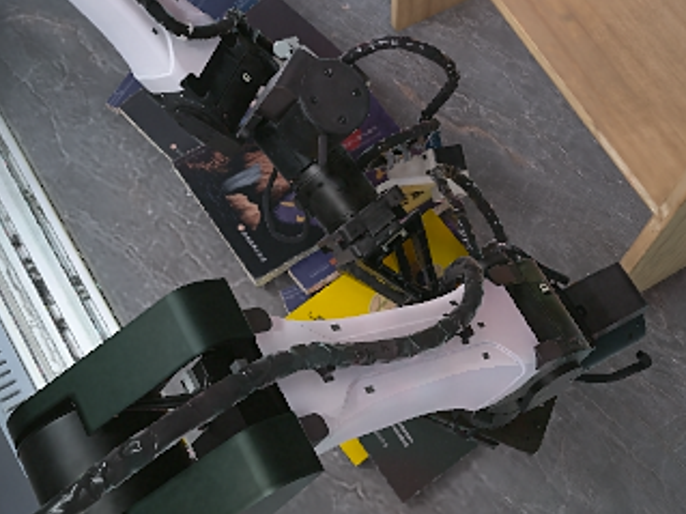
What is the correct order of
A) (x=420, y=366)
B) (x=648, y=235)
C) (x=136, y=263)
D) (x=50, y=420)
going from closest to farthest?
(x=50, y=420)
(x=420, y=366)
(x=648, y=235)
(x=136, y=263)

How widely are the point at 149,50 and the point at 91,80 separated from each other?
298 millimetres

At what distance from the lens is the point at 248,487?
31.2 centimetres

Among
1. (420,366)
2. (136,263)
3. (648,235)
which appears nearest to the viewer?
(420,366)

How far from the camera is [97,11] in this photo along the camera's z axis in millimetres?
637

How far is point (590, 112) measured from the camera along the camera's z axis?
64.5 centimetres

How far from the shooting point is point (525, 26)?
2.227ft

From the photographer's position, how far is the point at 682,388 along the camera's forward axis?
76.9cm

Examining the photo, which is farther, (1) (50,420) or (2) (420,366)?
(2) (420,366)

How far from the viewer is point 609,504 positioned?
0.730 meters

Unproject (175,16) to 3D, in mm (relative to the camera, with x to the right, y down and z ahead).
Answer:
(-122, -178, 651)

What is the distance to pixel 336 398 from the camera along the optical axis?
1.147 feet

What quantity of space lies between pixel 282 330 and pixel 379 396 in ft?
0.173

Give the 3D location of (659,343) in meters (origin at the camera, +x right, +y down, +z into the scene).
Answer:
(0.309, 0.084, 0.788)

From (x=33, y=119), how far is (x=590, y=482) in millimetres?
661

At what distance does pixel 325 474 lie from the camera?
2.457ft

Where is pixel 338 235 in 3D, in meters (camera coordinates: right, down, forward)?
(-0.002, -0.017, 0.690)

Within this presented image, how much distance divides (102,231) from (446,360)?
0.533 meters

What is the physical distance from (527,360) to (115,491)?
0.715ft

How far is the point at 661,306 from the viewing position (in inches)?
31.61

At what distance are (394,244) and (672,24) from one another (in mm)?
291

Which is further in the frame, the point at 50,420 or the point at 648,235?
the point at 648,235
